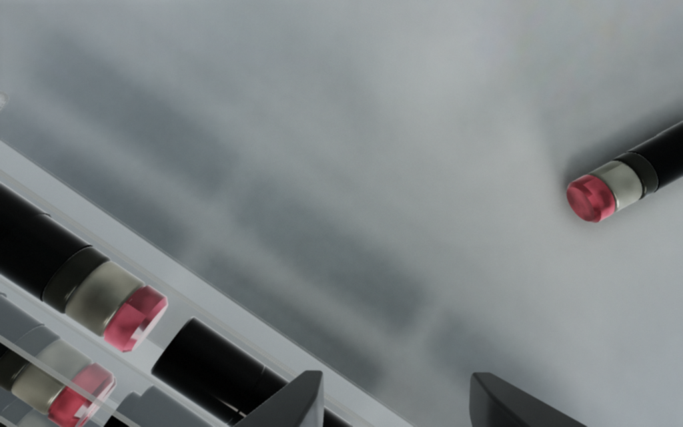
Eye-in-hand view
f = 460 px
How far back from the lens is the point at (480, 392)? 0.093 m
What's the z-distance of the black lipstick at pixel (197, 349) from the camera? 0.122 m
Report the depth value at the point at (637, 162). 0.170 m
What is the depth value of the point at (65, 243)? 0.120 m
How far away does the point at (490, 422) sit from the point where this was shot? 0.087 m
Pick the farther one: the point at (310, 398) or the point at (569, 203). the point at (569, 203)
For the log: distance between the black lipstick at pixel (197, 349) and the point at (310, 398)? 0.049 m
